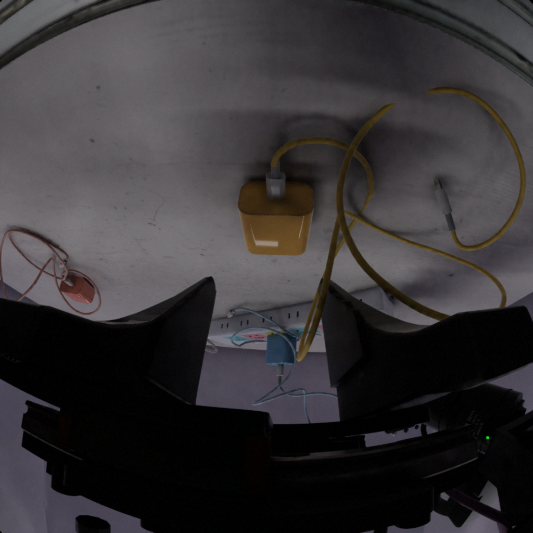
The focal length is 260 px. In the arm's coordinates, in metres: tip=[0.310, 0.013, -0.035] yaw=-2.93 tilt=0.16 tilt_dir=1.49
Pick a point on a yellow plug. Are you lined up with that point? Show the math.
Yellow plug: pixel (283, 205)
Where the gripper would land: (268, 237)
Gap right in the image ≈ 0.009 m
Gap up in the image ≈ 0.021 m
Image right, in the arm's axes = (cos(yaw), sin(yaw)) = (cos(-2.93), sin(-2.93)) = (-0.978, -0.210)
Image up, in the arm's axes = (-sin(yaw), cos(yaw)) = (0.210, -0.978)
Move = gap right × image right + gap up × image up = 0.009 × (-0.978, -0.210) + 0.021 × (0.210, -0.978) = (-0.004, -0.022) m
New position = tip + move = (0.310, 0.013) + (-0.004, -0.022) = (0.306, -0.009) m
Length of the move = √((-0.004)² + (-0.022)²) = 0.022 m
Lined up (within 0.02 m)? 0.022 ≥ 0.02, so no
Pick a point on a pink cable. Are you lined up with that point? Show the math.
Pink cable: pixel (47, 241)
Where the gripper would land: (268, 237)
Gap right in the image ≈ -0.253 m
Gap up in the image ≈ -0.043 m
Image right, in the arm's axes = (cos(yaw), sin(yaw)) = (cos(-2.93), sin(-2.93)) = (-0.978, -0.210)
Image up, in the arm's axes = (-sin(yaw), cos(yaw)) = (0.210, -0.978)
Move = gap right × image right + gap up × image up = -0.253 × (-0.978, -0.210) + (-0.043) × (0.210, -0.978) = (0.238, 0.095) m
New position = tip + move = (0.310, 0.013) + (0.238, 0.095) = (0.548, 0.108) m
Length of the move = √(0.238² + 0.095²) = 0.256 m
Lined up (within 0.02 m)? 0.256 ≥ 0.02, so no
